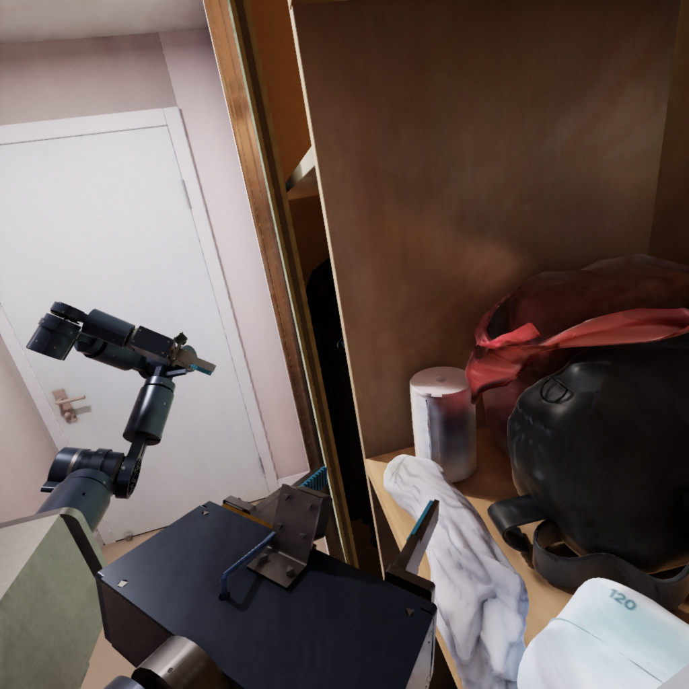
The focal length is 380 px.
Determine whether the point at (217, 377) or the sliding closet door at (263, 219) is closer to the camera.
sliding closet door at (263, 219)
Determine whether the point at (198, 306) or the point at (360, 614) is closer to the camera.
point at (360, 614)
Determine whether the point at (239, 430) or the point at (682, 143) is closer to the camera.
point at (682, 143)
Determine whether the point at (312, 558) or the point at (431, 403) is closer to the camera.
point at (312, 558)
